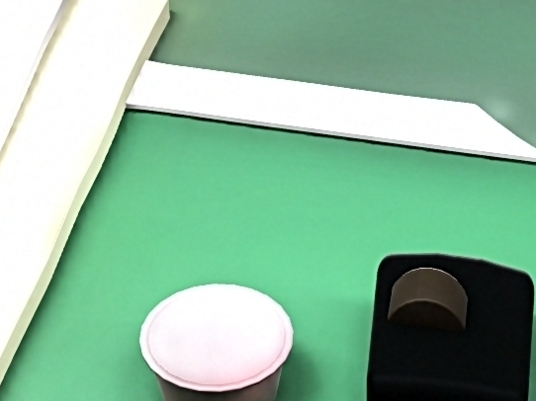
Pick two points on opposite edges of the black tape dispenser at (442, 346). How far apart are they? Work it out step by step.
Physical size: about 9.2 cm
Edges: (369, 340), (530, 355)
Size in pixels = sqrt((530 - 369)^2 + (355 - 340)^2) = 162 px
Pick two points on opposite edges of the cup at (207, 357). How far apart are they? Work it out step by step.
Physical size: about 8.1 cm
Edges: (142, 357), (287, 357)
Size in pixels = 287 - 142 = 145 px
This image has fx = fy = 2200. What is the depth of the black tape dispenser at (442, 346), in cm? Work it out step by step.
Distance from the camera = focal length * physical size / size in pixels = 2200 * 9.2 / 162 = 124.9 cm
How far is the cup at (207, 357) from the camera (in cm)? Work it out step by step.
Distance from the camera = focal length * physical size / size in pixels = 2200 * 8.1 / 145 = 122.9 cm
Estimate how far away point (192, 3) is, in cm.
154.8
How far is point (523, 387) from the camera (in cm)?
122.6
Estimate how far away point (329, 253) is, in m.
1.368
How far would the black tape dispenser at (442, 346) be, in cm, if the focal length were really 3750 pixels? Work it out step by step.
Distance from the camera = focal length * physical size / size in pixels = 3750 * 9.2 / 162 = 213.0 cm
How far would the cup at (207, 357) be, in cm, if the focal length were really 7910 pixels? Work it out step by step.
Distance from the camera = focal length * physical size / size in pixels = 7910 * 8.1 / 145 = 441.9 cm
